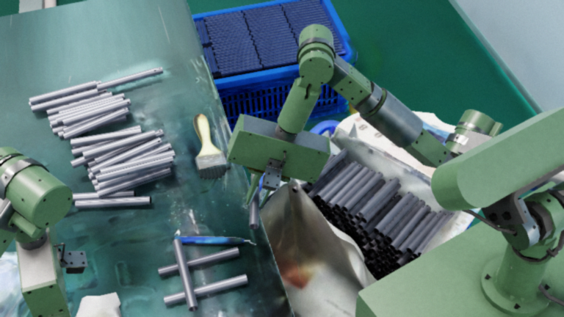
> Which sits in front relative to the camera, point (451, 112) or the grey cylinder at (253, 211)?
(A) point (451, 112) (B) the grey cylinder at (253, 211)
B
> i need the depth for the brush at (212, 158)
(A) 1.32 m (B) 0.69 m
A
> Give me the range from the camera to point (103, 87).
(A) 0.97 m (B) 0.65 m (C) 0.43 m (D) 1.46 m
D
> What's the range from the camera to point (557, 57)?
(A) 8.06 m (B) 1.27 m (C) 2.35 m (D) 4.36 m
C
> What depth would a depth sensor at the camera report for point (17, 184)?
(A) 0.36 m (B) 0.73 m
B
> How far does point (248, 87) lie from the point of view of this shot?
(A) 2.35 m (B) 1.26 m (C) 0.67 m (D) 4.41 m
A
